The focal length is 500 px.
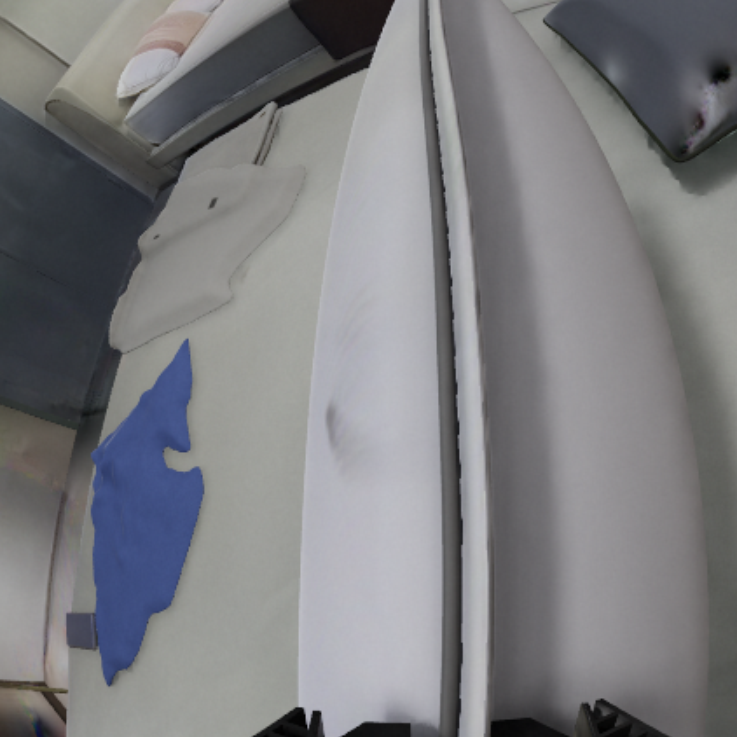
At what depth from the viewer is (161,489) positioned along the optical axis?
2.413 feet

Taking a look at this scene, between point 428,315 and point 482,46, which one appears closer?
point 428,315

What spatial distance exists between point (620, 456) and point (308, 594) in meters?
0.099

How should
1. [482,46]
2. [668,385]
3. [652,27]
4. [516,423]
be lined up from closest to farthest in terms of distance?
[516,423] < [668,385] < [482,46] < [652,27]

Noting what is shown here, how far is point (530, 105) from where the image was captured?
14.6 centimetres

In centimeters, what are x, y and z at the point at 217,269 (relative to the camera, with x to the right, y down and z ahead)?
(-27.7, -18.0, 86.8)

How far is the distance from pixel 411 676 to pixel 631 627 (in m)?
0.051

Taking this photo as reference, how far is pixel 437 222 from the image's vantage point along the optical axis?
120mm

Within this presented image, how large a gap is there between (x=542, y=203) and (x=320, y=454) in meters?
0.097

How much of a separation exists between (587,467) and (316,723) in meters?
0.077

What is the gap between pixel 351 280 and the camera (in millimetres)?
143

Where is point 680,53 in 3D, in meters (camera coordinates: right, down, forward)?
(0.300, -0.324, 0.356)

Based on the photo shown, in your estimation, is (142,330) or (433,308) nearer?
(433,308)

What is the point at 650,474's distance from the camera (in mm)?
108

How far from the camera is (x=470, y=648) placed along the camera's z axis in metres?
0.073

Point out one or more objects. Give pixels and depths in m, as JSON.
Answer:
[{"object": "loose beige garment", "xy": [182, 247], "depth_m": 0.992}, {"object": "cushion", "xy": [647, 21], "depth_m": 0.393}]

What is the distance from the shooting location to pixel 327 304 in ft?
0.540

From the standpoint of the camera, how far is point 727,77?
1.080 ft
